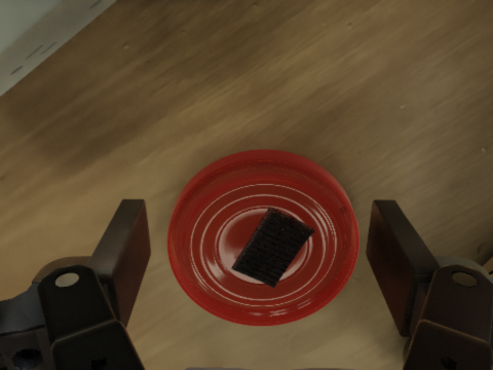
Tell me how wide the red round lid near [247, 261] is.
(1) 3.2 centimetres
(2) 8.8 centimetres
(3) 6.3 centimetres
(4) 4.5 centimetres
(2) 8.8 centimetres
